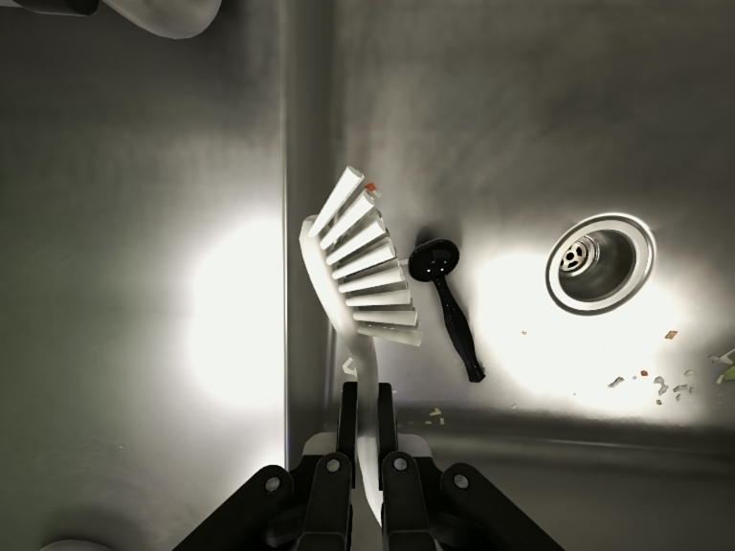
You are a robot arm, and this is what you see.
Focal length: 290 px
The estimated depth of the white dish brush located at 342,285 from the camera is 10.2 cm.
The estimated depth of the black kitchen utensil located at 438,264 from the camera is 32.4 cm.
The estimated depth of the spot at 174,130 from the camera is 13.6 cm.
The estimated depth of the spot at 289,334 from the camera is 17.3 cm.
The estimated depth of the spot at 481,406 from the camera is 38.8 cm.
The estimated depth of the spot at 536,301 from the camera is 34.7 cm.
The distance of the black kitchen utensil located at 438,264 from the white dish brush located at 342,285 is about 24.1 cm.
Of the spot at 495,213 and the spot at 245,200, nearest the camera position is the spot at 245,200.
